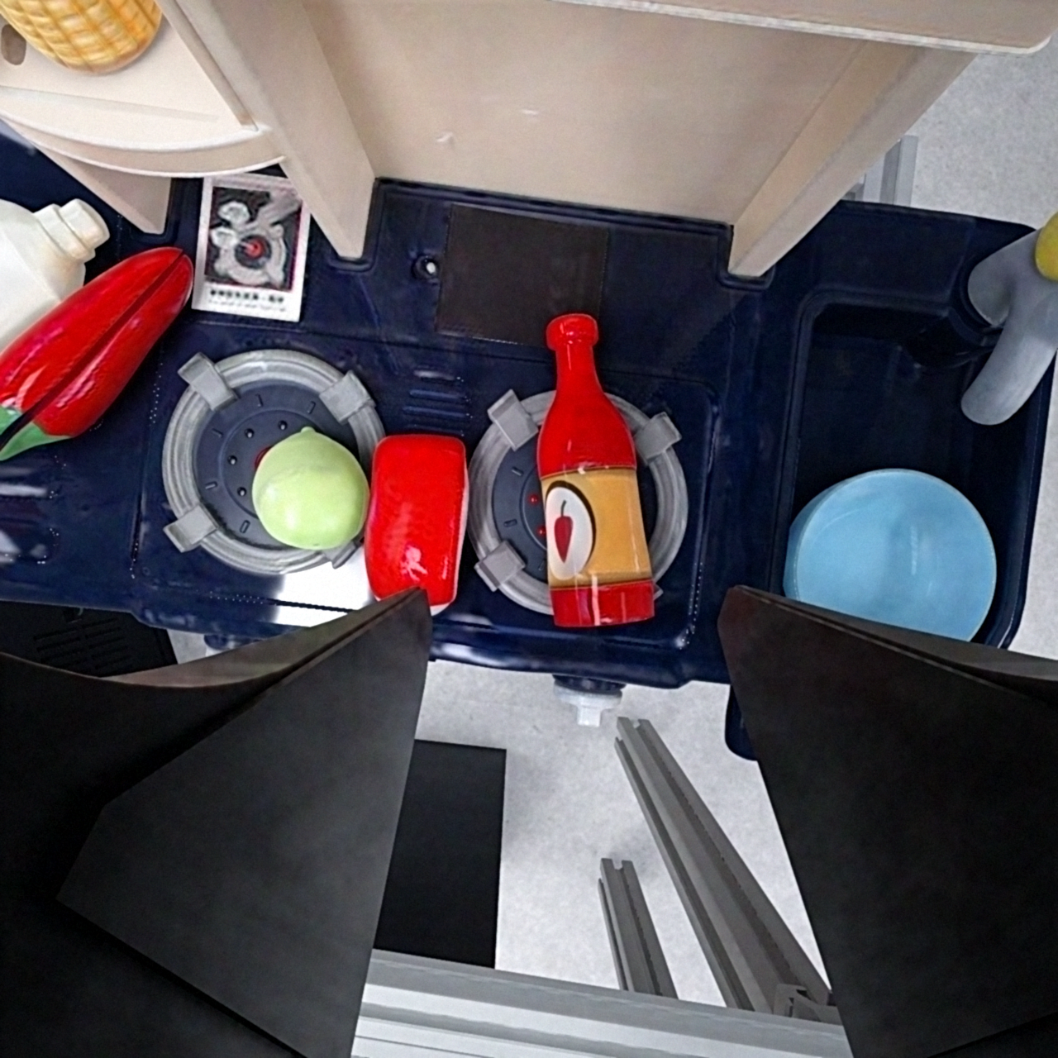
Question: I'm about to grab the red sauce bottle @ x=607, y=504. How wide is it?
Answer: About 31mm

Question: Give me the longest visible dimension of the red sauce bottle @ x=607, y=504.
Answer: About 98mm

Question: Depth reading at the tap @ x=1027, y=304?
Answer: About 200mm

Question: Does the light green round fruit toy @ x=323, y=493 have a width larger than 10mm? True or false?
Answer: True

